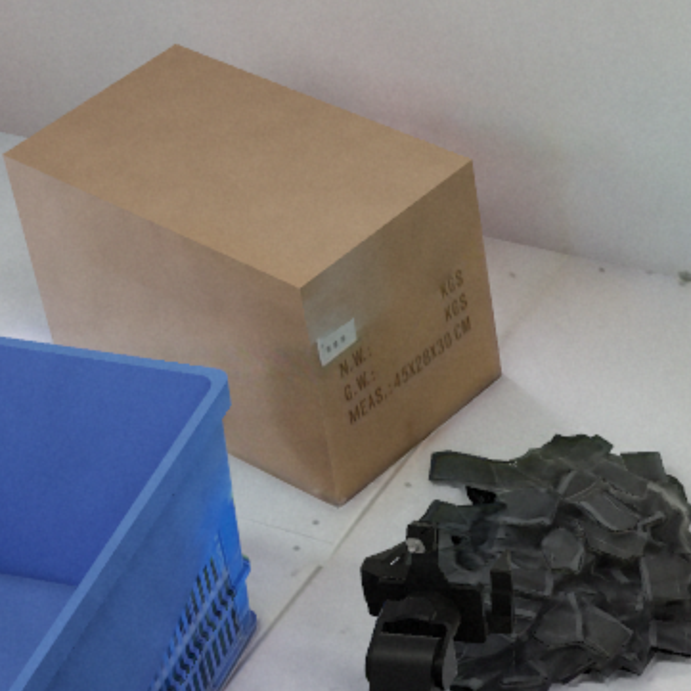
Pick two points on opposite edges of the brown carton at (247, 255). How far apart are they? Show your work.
Physical size ≈ 58.7 cm
Opposite edges: (21, 142), (497, 380)
Size in the image = sqrt((497 - 21)^2 + (380 - 142)^2) = 532 px
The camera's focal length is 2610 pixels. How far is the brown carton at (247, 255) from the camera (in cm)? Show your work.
Depth = focal length * physical size / size in the image = 2610 * 58.7 / 532 = 288.0 cm
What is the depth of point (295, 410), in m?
2.81
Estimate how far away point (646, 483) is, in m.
2.75
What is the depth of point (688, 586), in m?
2.67
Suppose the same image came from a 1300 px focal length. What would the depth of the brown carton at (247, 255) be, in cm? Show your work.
Depth = focal length * physical size / size in the image = 1300 * 58.7 / 532 = 143.4 cm
